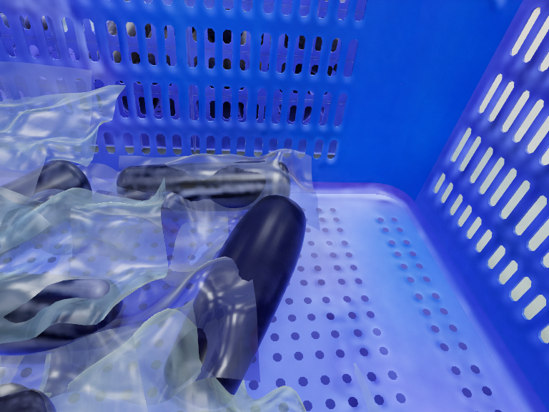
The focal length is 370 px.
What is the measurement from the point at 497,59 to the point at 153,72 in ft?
0.804

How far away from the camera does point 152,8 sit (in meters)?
0.250

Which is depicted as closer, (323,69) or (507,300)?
(507,300)

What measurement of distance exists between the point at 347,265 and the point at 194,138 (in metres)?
0.207

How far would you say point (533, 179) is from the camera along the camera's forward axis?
0.219 m

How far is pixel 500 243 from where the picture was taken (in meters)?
0.240

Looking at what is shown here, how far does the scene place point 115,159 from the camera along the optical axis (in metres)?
0.309

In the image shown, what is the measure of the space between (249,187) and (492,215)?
0.174 m

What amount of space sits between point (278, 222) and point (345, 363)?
0.095 metres

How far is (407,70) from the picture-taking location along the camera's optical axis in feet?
0.969

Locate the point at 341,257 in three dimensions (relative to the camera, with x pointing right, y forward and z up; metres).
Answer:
(0.052, 0.285, -0.041)

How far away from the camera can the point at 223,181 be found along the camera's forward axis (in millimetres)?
285

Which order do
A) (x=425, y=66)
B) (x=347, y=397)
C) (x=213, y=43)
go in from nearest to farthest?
(x=347, y=397) → (x=425, y=66) → (x=213, y=43)

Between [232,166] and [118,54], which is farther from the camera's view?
[118,54]

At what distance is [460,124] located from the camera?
0.284 metres

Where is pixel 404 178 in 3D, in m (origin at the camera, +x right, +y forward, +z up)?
(0.122, 0.344, 0.026)

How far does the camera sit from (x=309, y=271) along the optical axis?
10.69 inches
